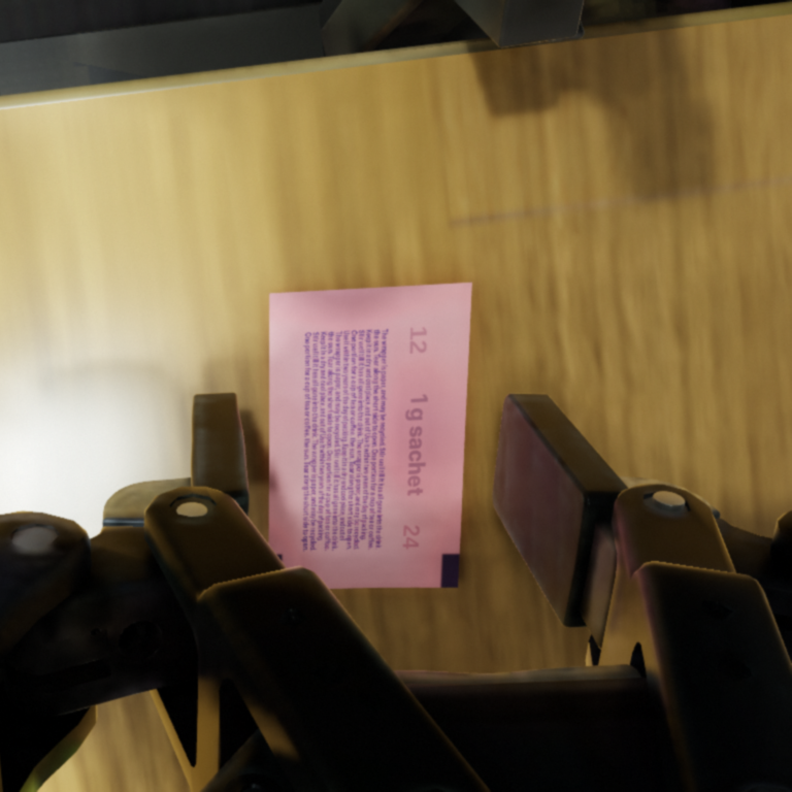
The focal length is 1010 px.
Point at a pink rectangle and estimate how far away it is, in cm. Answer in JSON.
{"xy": [395, 369], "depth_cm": 17.5}
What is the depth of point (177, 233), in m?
0.172
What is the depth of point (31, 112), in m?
0.168
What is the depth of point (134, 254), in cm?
17.2
